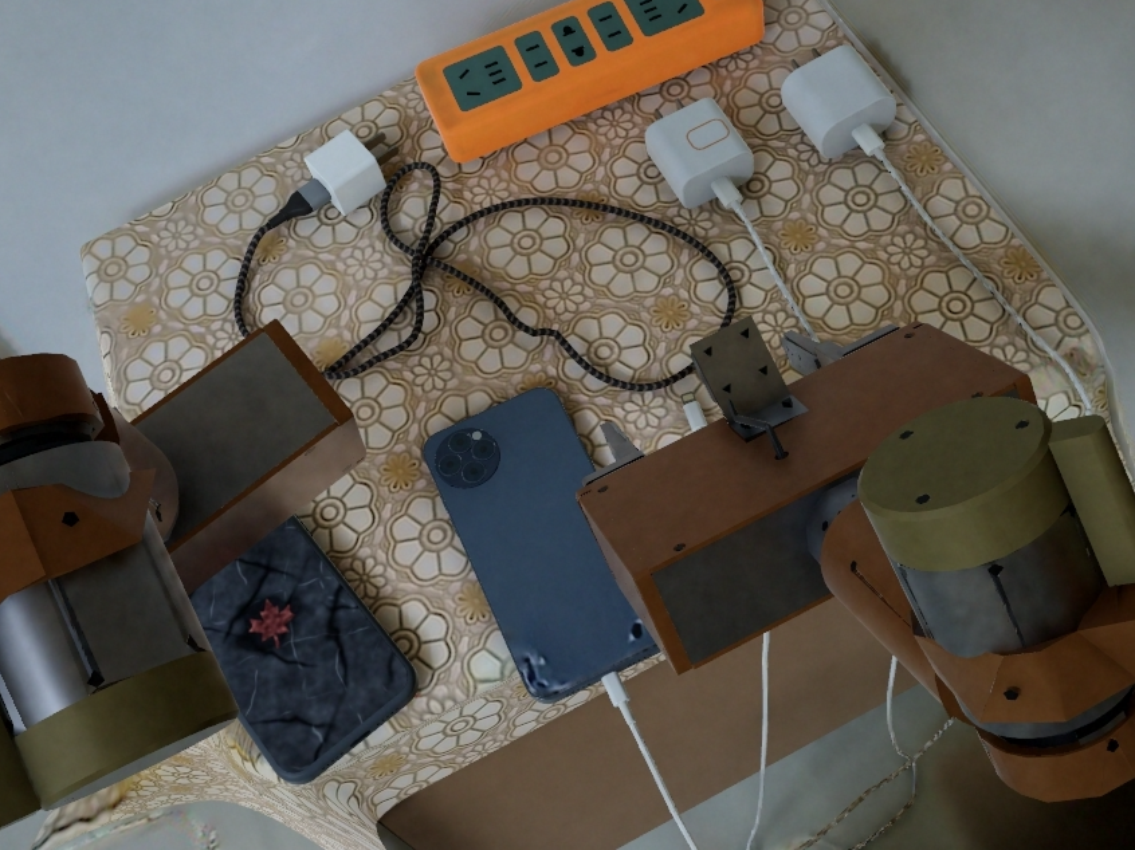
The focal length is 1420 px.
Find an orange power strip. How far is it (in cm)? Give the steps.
Pixel: (548, 50)
Edges: (572, 0), (613, 101)
Apparent size = √((613 - 572)² + (101 - 0)²) = 109 px
Real size ≈ 6.2 cm
Depth = focal length · real size / apparent size = 1420 · 6.2 / 109 = 80.8 cm
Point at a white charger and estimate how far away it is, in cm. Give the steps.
Pixel: (682, 146)
Edges: (666, 181), (737, 133)
Apparent size = √((737 - 666)² + (181 - 133)²) = 86 px
Real size ≈ 4.4 cm
Depth = focal length · real size / apparent size = 1420 · 4.4 / 86 = 72.7 cm
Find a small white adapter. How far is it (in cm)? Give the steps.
Pixel: (345, 170)
Edges: (270, 223), (372, 154)
Apparent size = √((372 - 270)² + (223 - 154)²) = 123 px
Real size ≈ 6.5 cm
Depth = focal length · real size / apparent size = 1420 · 6.5 / 123 = 75.0 cm
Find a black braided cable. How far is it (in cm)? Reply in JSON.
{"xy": [519, 325], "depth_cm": 70.2}
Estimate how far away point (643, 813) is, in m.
1.01
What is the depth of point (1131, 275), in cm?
63.4
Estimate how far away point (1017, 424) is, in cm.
33.4
